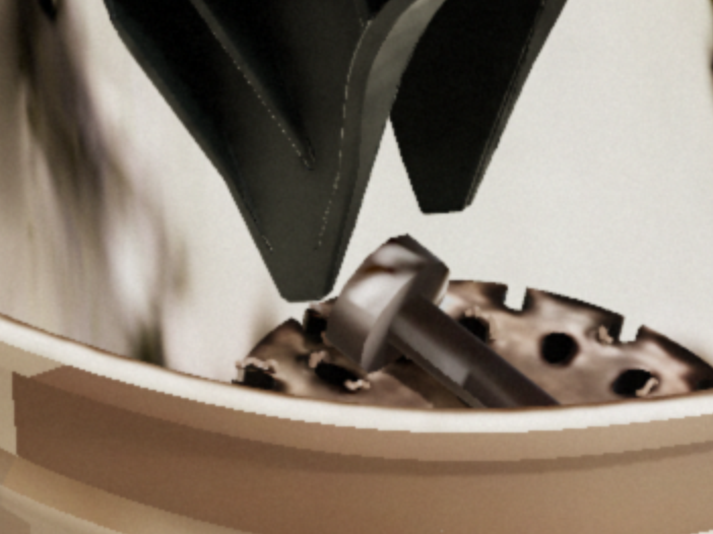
the dark bolt near 405,317 depth value - 73.7 centimetres
estimated depth of the point at 480,283 - 77.9 centimetres
the point at 55,496 camera distance - 62.5 centimetres
the point at 92,303 to the dark bolt near 405,317 straight line - 10.8 centimetres
the point at 460,396 z distance from camera - 73.4 centimetres
estimated depth of the point at 214,153 - 71.6 centimetres
